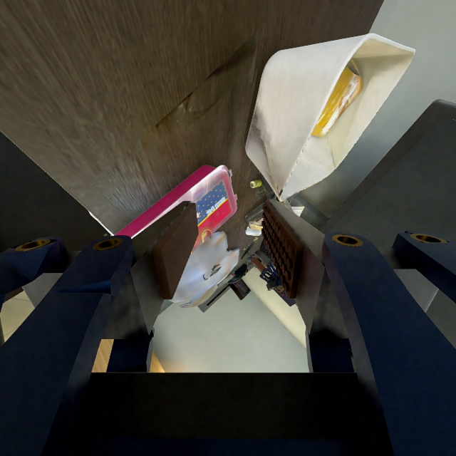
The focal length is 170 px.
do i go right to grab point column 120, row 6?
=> No
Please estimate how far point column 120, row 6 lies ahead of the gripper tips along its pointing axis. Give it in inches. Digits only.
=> 1.5
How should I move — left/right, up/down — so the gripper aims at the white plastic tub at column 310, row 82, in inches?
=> right by 2.5; up by 3.5
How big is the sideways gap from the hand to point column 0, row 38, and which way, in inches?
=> left by 4.1
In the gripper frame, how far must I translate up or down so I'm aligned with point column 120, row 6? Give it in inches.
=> up by 4.3
